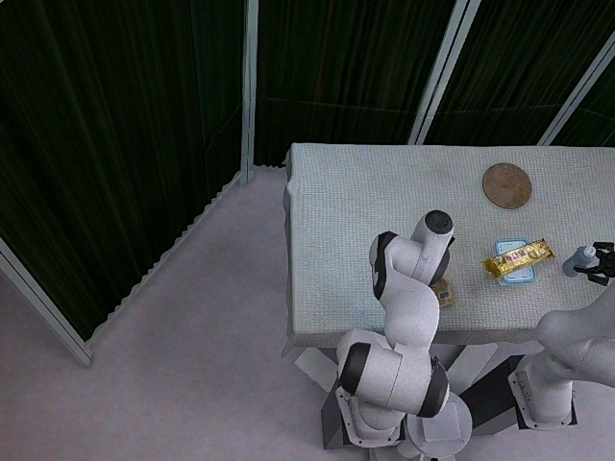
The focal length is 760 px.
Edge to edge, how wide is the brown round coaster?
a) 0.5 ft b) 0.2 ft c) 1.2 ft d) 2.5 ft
a
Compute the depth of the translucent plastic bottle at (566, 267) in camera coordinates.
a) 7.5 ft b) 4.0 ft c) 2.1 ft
a
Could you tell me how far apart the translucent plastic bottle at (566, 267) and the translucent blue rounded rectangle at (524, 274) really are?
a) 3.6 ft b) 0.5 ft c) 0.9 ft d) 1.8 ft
b
